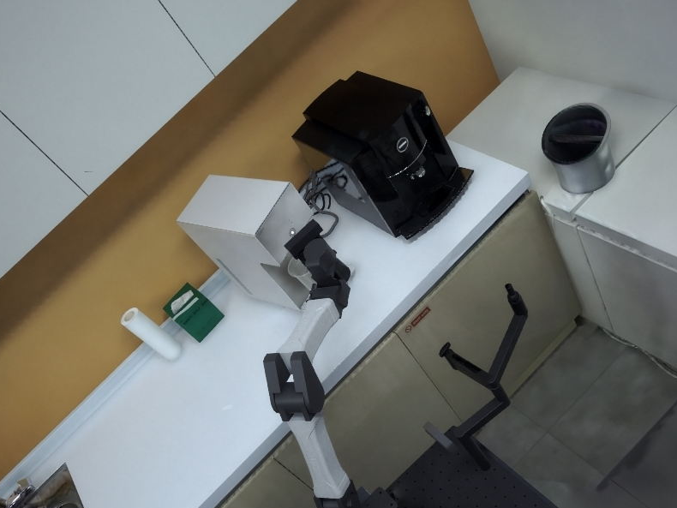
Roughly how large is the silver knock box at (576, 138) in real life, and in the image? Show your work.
True size ≈ 24.5 cm
Edges: (573, 104), (581, 194)
Size in pixels = √((581 - 573)² + (194 - 104)²) = 90 px
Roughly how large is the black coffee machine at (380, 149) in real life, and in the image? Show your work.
True size ≈ 49.1 cm
Edges: (334, 83), (432, 221)
Size in pixels = √((432 - 334)² + (221 - 83)²) = 169 px
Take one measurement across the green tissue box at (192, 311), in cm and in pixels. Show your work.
True size ≈ 15.8 cm
Edges: (174, 295), (212, 329)
Size in pixels = √((212 - 174)² + (329 - 295)²) = 51 px
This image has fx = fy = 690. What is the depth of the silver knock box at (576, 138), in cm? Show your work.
Depth = focal length × true size / size in pixels = 690 × 24.5 / 90 = 187.8 cm
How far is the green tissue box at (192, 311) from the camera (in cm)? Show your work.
Depth = focal length × true size / size in pixels = 690 × 15.8 / 51 = 213.8 cm
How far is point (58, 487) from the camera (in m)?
2.103
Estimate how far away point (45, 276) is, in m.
1.962
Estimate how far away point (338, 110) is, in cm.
191.3
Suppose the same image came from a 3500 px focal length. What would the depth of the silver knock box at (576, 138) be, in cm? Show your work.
Depth = focal length × true size / size in pixels = 3500 × 24.5 / 90 = 952.8 cm
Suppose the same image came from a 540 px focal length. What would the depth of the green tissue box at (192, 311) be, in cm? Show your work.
Depth = focal length × true size / size in pixels = 540 × 15.8 / 51 = 167.3 cm
